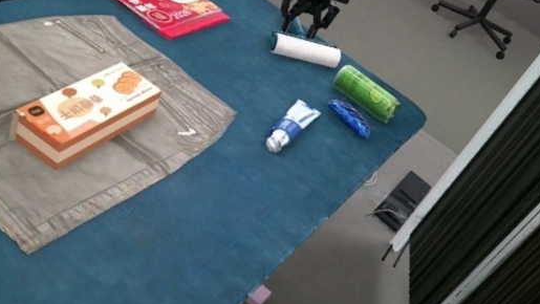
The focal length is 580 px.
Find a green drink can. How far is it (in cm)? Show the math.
Location: (368, 98)
Edges: (337, 72), (394, 114)
Apparent span = √((394 − 337)² + (114 − 72)²) = 71 px
Physical span ≈ 15.5 cm
Distance = focal length × physical span ÷ apparent span = 580 × 15.5 ÷ 71 = 126.6 cm
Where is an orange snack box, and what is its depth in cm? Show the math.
Location: (82, 115)
Edges: (68, 86), (101, 144)
Apparent span = √((101 − 68)² + (144 − 86)²) = 67 px
Physical span ≈ 10.2 cm
Distance = focal length × physical span ÷ apparent span = 580 × 10.2 ÷ 67 = 88.3 cm
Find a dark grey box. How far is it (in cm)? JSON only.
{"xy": [416, 187], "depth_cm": 246.8}
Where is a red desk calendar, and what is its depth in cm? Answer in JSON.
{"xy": [187, 16], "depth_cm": 127.6}
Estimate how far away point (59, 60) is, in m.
1.007
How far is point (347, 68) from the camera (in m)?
1.274
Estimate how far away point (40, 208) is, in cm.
76.8
